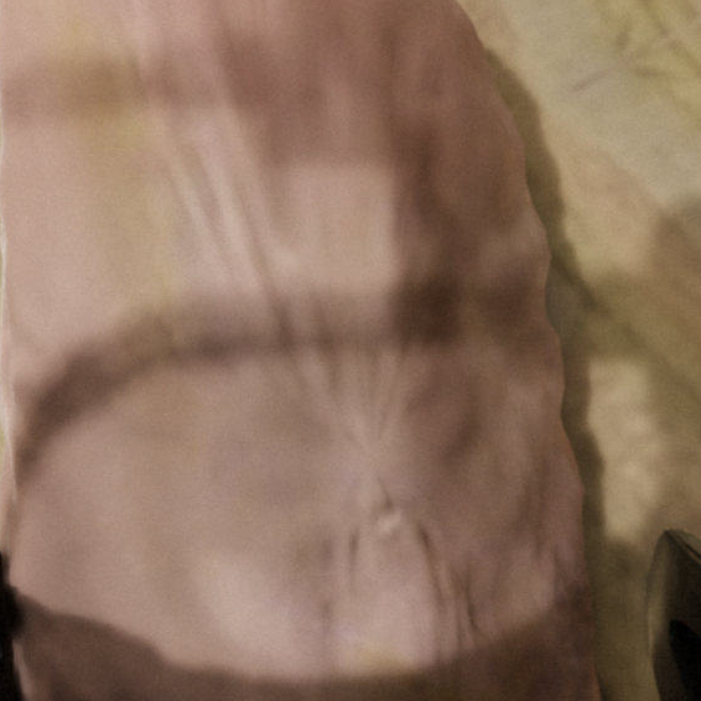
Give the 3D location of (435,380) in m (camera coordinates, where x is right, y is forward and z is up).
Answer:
(0.009, 0.074, -0.003)

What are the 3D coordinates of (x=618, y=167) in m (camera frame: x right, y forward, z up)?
(0.051, 0.127, 0.035)

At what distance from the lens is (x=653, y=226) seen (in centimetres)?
12.5

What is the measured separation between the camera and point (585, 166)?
0.13 m

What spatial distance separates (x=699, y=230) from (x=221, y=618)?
0.11m

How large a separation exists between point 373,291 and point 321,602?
0.111ft

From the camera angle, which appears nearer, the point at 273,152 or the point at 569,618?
the point at 273,152

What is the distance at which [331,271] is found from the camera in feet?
0.23

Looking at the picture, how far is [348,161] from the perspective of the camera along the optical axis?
0.07 meters

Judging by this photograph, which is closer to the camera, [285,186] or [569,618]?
[285,186]

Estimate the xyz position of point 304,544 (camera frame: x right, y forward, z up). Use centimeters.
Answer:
(-0.5, 7.0, -2.1)

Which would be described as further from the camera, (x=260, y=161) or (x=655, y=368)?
(x=655, y=368)

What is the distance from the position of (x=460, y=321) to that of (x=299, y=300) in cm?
2.0

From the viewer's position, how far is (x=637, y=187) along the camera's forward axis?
126 millimetres

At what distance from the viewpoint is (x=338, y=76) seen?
72 millimetres

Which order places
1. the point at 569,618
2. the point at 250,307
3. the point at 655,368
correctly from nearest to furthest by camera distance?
the point at 250,307 → the point at 569,618 → the point at 655,368

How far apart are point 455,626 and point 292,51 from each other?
65mm

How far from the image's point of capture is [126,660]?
0.252 feet

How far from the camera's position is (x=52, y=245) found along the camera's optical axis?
0.250 ft

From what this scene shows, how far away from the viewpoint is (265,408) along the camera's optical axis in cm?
7.0

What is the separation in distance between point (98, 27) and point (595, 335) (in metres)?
0.09

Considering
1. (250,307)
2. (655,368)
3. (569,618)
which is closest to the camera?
(250,307)

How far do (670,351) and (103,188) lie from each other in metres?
0.10
